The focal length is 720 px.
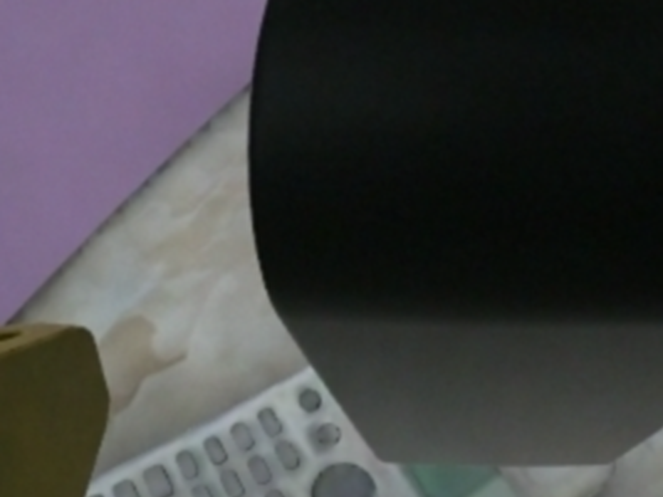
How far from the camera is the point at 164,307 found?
0.821 feet

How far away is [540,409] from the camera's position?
0.245 feet

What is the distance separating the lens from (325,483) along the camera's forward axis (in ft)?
0.668

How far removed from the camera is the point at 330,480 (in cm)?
20.4

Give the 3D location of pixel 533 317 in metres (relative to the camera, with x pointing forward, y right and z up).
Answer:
(0.048, 0.014, -0.005)

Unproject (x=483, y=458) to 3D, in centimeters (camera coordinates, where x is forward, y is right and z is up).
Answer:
(11.1, 2.3, -3.4)

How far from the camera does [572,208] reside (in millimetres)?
42

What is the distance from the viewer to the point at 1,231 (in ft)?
0.880

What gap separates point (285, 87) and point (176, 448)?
192mm

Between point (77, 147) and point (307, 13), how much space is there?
257 mm

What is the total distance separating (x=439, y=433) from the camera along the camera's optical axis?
0.092 meters

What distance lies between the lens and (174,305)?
0.250 meters

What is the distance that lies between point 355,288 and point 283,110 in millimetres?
13

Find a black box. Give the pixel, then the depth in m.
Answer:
(557,28), 0.042 m

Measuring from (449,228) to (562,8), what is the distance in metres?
0.016
